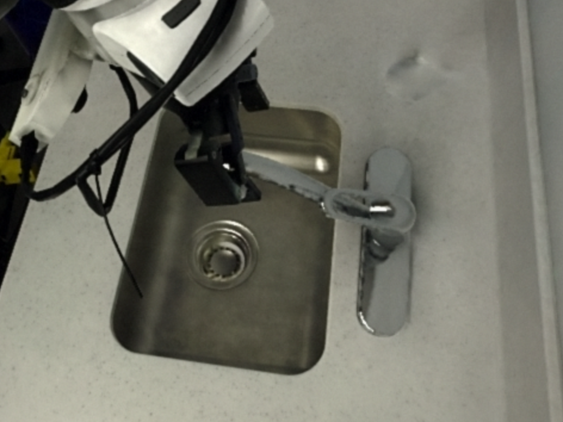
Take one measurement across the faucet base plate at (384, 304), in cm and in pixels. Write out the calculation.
Physical span ≈ 10.9 cm
Edges: (380, 337), (385, 247)
Span in the image = √((385 - 380)² + (337 - 247)²) = 90 px
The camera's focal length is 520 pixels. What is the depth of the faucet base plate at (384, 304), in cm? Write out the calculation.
Depth = focal length × physical span / span in the image = 520 × 10.9 / 90 = 63.0 cm
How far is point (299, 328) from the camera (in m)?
0.774
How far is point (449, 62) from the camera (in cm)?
77.1
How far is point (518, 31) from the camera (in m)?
0.665
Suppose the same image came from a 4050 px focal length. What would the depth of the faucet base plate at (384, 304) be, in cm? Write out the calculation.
Depth = focal length × physical span / span in the image = 4050 × 10.9 / 90 = 490.5 cm
